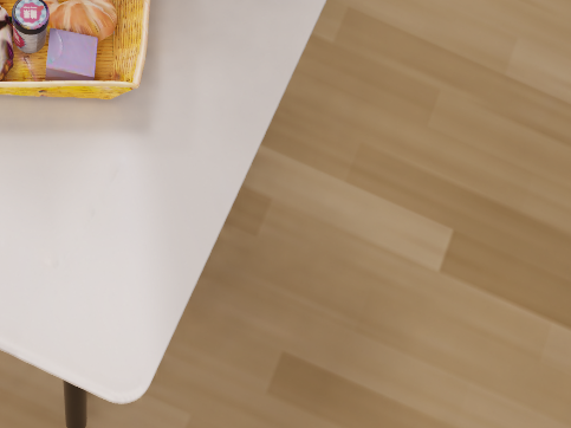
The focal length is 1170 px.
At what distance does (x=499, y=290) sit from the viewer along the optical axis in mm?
2459

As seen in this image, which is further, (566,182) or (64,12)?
(566,182)

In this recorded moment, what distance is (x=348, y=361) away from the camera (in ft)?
7.678

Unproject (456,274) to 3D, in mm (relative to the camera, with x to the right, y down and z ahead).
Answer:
(347, 125, 2448)

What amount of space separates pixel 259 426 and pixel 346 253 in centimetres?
39.9

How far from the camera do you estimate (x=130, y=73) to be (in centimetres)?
156.0

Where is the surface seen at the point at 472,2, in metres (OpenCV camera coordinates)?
(0.409, -0.465, 2.658)

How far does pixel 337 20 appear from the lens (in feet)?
8.436

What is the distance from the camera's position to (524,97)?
2612 mm

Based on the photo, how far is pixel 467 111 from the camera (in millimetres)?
2571

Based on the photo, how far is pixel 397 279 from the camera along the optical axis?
7.929 ft

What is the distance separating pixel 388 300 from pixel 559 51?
715mm

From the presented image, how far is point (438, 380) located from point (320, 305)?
10.74 inches

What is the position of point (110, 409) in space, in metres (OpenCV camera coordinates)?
(-0.331, 0.372, 2.206)

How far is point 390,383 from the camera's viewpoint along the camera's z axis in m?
2.345

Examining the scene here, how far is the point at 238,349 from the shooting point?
2298 millimetres

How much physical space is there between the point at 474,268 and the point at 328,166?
1.199 ft

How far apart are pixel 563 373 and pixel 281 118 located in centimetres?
76.7

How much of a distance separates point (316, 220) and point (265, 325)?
24.9 centimetres
